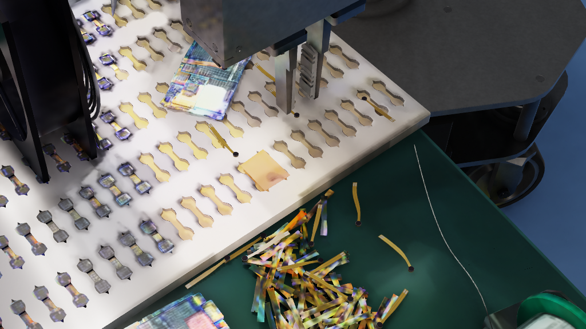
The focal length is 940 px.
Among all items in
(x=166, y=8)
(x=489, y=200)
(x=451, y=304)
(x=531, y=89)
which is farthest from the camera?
(x=531, y=89)

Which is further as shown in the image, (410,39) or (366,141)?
(410,39)

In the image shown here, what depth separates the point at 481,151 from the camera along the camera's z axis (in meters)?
1.342

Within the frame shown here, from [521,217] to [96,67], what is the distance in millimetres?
1075

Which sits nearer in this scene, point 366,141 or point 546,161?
point 366,141

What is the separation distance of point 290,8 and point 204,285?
0.564ft

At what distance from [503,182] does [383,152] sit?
898 mm

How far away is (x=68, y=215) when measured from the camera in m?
0.581

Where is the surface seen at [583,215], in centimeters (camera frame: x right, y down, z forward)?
(49.2, 8.6, 159.7)

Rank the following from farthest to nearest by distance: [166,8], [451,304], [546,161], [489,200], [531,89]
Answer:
[546,161], [531,89], [166,8], [489,200], [451,304]

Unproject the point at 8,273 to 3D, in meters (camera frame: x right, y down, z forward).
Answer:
(-0.167, 0.064, 0.553)

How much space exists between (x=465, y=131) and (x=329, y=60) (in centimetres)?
72.4

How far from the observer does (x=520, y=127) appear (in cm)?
133.8

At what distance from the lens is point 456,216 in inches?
23.77

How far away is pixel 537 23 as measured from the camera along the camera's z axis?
1342 millimetres

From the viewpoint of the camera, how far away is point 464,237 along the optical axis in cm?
59.4

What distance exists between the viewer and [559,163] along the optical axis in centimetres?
166.8

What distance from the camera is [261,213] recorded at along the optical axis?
1.930 feet

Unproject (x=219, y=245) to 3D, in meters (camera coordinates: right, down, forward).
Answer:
(-0.045, 0.049, 0.571)

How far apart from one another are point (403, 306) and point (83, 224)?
0.201 metres

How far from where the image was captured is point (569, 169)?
5.447 ft

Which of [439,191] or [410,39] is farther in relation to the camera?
[410,39]
